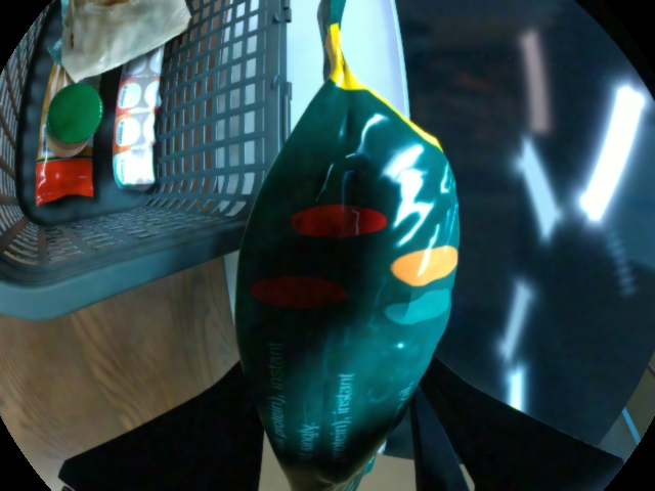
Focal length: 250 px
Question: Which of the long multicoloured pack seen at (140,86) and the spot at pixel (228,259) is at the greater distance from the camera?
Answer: The farther one is the spot at pixel (228,259).

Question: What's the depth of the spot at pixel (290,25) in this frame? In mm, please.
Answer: The depth is 367 millimeters.

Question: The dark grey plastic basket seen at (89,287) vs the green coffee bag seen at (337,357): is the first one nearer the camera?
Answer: No.

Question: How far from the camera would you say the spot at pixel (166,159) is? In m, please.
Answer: It's about 0.310 meters away.

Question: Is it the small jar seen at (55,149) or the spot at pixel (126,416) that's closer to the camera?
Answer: The small jar seen at (55,149) is closer to the camera.

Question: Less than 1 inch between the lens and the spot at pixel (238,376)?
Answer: No.

